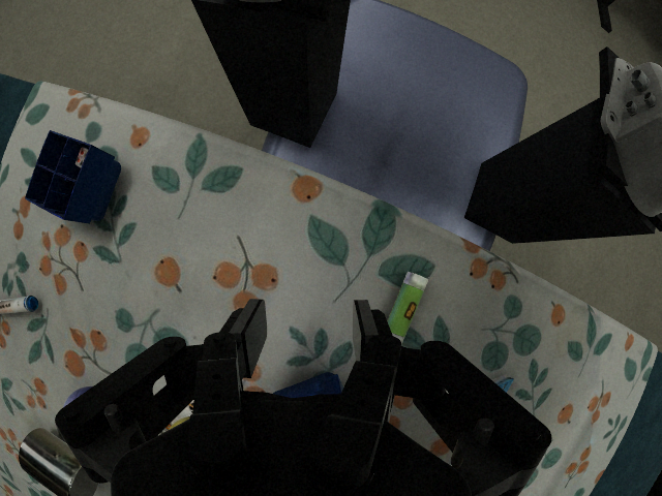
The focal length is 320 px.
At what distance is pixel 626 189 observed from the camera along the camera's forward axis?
255 millimetres

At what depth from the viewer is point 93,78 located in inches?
37.32

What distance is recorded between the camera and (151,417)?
0.085m

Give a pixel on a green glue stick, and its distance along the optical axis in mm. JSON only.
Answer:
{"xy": [412, 284], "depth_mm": 235}

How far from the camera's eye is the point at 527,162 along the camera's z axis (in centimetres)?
45.7

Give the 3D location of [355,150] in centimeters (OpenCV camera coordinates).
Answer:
(5.1, -20.3, 64.4)

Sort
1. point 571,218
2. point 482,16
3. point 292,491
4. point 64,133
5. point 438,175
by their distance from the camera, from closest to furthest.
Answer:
point 292,491 → point 64,133 → point 571,218 → point 438,175 → point 482,16

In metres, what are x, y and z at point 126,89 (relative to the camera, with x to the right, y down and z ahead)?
(-0.788, -0.613, 0.956)

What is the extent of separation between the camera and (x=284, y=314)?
0.808ft

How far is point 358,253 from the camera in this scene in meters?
0.250

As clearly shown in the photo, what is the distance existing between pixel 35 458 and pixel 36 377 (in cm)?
9.4

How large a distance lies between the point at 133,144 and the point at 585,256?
1469mm

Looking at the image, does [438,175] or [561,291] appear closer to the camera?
[561,291]

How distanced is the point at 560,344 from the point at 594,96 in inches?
61.47

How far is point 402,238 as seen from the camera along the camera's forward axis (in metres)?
0.253

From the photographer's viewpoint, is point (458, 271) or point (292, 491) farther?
point (458, 271)

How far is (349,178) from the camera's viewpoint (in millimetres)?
642

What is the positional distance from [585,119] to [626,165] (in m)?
0.111
